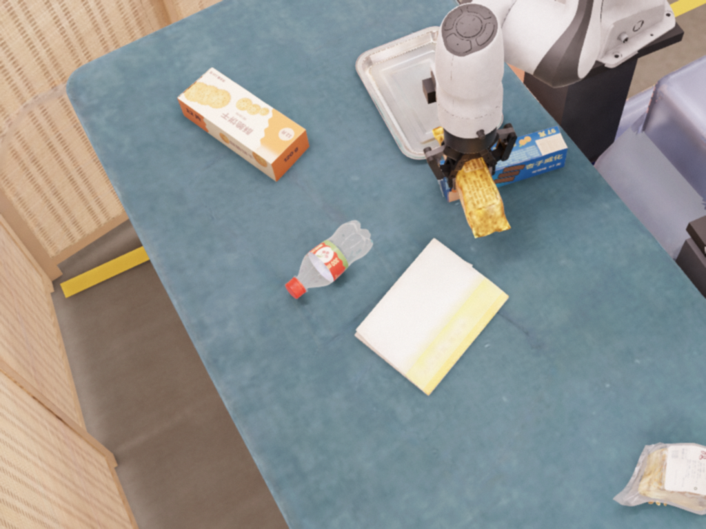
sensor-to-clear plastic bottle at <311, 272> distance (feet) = 4.7
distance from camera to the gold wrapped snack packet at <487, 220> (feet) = 4.6
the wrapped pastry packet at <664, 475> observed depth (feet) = 4.1
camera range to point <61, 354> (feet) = 7.2
